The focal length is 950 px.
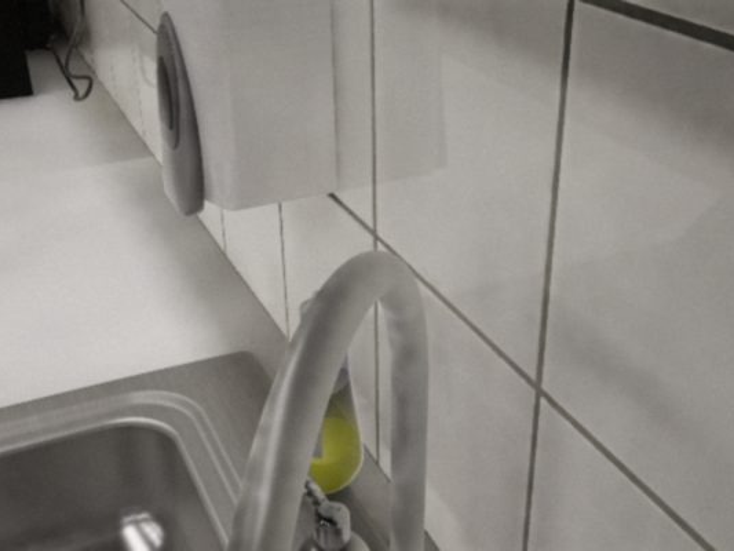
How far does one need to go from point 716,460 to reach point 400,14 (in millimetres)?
307

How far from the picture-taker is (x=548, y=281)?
1.520ft

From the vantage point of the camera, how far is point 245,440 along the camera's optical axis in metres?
0.777

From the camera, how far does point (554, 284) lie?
45.7cm

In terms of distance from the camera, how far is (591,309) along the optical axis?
43.2cm

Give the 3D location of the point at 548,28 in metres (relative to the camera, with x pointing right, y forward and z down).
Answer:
(0.080, 0.417, -0.109)

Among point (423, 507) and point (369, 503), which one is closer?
point (423, 507)

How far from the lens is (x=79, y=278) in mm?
1039

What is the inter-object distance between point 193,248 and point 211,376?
277 millimetres

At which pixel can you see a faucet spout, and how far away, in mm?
(259, 526), 264 mm

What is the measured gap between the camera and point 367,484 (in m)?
0.734

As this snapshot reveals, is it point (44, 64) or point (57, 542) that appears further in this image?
point (44, 64)

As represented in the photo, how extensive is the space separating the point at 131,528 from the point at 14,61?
39.64 inches

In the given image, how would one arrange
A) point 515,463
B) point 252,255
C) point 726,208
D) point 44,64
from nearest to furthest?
point 726,208, point 515,463, point 252,255, point 44,64

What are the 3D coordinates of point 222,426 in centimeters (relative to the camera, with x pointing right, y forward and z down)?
(-12.1, 79.4, 12.6)

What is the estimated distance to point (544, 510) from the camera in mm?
513

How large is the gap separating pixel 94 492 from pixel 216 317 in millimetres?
213

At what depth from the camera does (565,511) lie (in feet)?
1.615
